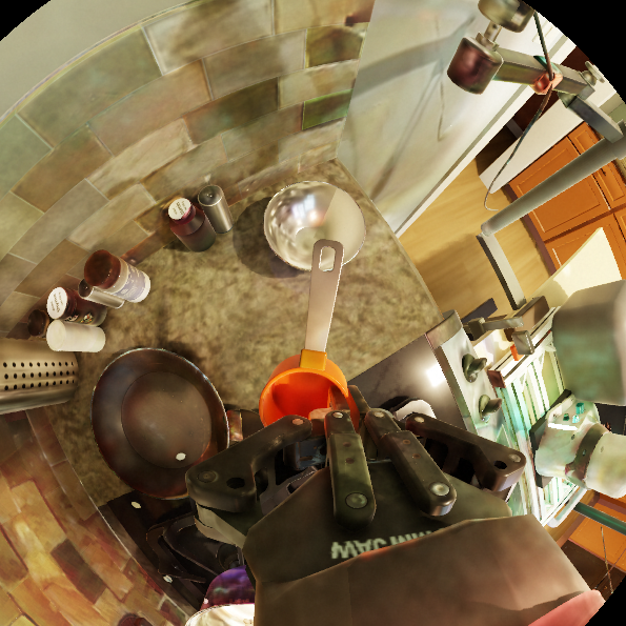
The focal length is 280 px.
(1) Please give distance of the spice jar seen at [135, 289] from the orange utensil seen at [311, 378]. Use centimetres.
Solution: ~27.4 cm.
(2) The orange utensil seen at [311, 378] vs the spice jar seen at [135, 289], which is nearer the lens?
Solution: The orange utensil.
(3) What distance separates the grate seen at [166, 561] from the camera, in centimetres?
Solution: ~25.7 cm.
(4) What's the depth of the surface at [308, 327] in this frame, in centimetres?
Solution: ~14.8 cm.
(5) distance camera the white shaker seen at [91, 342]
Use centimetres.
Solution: ~29.9 cm.
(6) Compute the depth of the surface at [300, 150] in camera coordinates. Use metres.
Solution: ~0.348 m.
